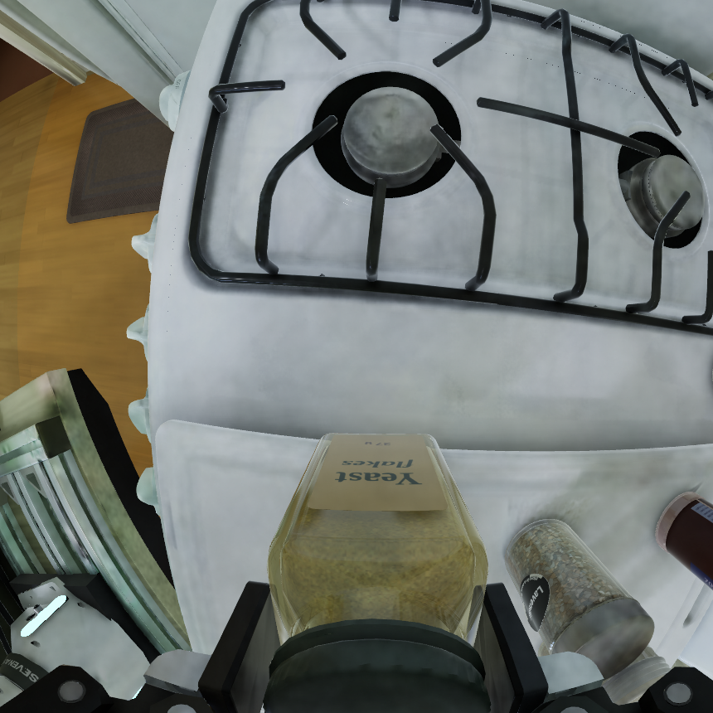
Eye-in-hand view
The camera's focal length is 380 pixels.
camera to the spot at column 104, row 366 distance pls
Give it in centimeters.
roughly 122.5 cm
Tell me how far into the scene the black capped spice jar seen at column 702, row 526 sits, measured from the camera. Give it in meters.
roughly 0.140 m
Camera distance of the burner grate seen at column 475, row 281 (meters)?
roughly 0.188 m
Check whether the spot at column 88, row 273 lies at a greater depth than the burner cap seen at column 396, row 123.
yes
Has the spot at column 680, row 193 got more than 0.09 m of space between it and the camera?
yes
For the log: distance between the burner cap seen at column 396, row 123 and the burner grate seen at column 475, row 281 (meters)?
roughly 0.116 m
